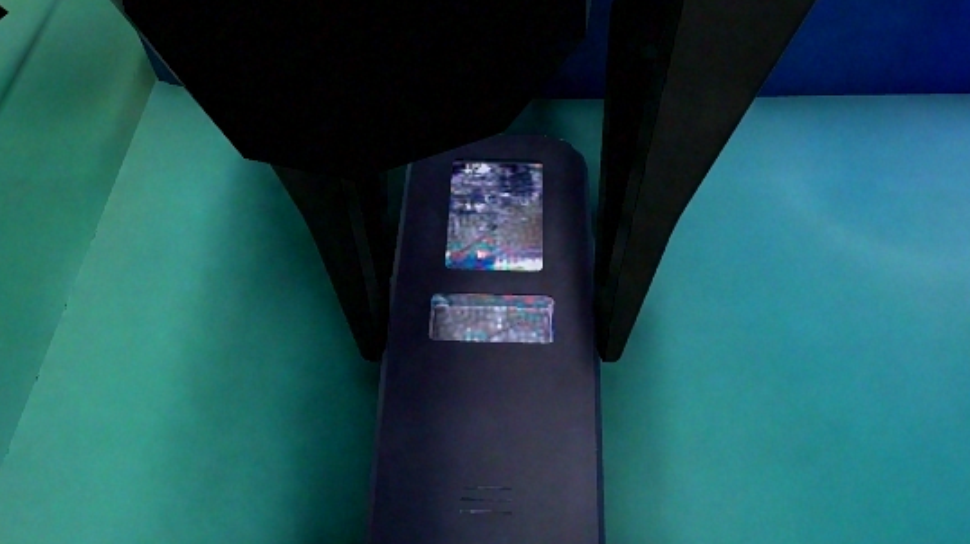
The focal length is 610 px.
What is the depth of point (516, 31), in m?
0.02
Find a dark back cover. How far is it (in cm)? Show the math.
Position in the image: (433, 395)
Edges: (380, 369), (600, 376)
Span in pixels = √((600 - 380)² + (376 - 369)²) = 220 px
Real span ≈ 4.7 cm
Depth = focal length × real span / span in pixels = 610 × 4.7 / 220 = 13.0 cm
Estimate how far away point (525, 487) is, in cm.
12.2
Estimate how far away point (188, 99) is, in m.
0.20
